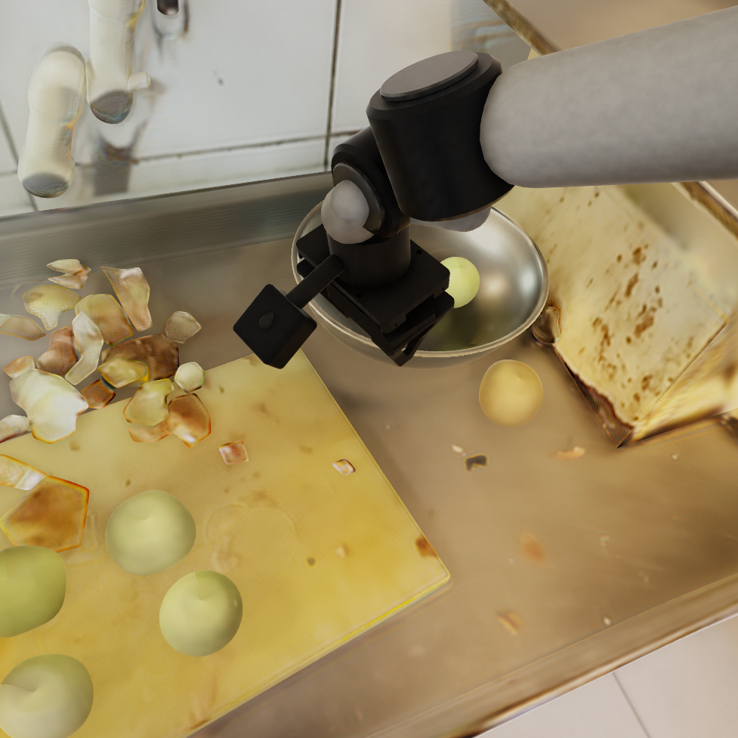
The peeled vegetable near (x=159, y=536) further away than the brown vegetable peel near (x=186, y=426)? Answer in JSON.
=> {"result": false}
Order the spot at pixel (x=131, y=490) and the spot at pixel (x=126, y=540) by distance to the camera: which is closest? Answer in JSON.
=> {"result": "spot at pixel (x=126, y=540)"}
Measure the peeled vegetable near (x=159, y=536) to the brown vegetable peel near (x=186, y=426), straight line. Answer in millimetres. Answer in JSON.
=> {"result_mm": 130}
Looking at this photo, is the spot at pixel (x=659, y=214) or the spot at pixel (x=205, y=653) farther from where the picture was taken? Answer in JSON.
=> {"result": "spot at pixel (x=659, y=214)"}
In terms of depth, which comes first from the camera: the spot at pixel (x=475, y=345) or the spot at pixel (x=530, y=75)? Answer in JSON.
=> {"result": "spot at pixel (x=530, y=75)"}
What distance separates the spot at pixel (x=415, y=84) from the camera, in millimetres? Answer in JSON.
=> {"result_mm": 278}
